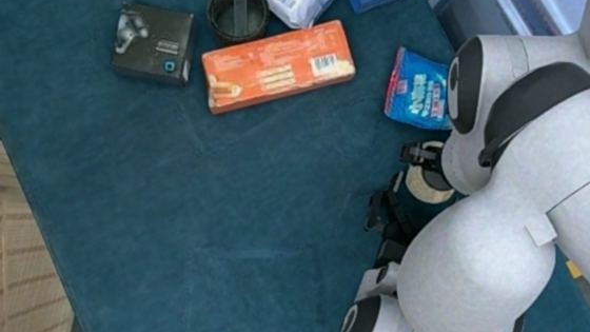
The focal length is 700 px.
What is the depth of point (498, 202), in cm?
56.5
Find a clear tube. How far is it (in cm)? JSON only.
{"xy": [241, 22], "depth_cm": 107.7}
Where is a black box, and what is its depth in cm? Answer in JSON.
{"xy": [159, 42], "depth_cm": 103.8}
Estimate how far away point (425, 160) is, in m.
0.958
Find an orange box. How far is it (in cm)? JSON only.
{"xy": [269, 79], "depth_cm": 106.4}
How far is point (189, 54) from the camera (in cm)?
107.7
